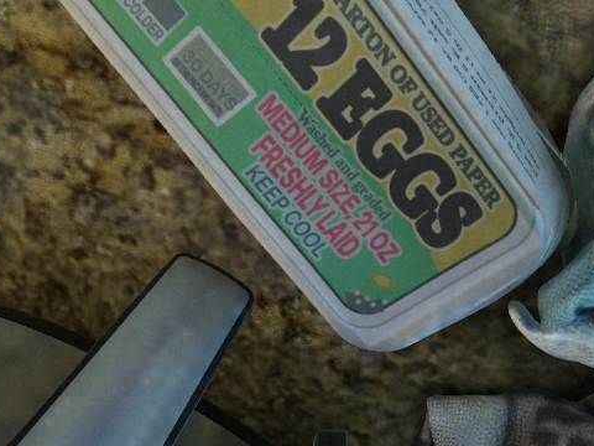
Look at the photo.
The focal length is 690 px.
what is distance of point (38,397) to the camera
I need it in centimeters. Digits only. 25.1
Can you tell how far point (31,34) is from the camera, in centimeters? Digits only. 29.8
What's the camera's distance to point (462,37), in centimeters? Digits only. 21.8
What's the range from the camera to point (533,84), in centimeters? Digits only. 26.2
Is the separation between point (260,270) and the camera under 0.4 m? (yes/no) yes
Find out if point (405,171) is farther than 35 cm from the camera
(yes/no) no
